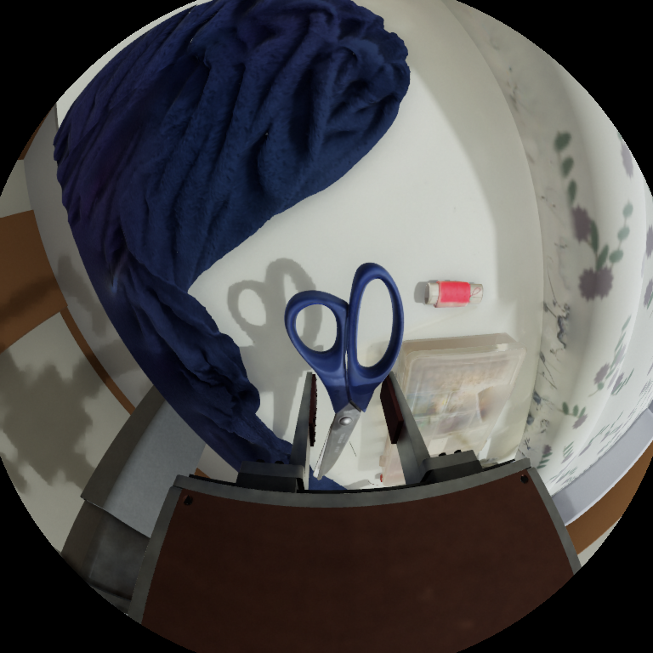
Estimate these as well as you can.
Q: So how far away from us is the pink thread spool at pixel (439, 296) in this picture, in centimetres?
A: 17.0 centimetres
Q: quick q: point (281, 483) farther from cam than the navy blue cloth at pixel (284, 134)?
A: No
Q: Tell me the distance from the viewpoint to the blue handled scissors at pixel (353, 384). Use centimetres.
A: 14.7 centimetres
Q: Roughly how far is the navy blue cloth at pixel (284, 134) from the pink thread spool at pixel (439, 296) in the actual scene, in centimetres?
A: 15.3 centimetres
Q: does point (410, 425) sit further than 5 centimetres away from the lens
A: Yes
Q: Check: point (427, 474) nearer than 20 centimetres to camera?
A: Yes
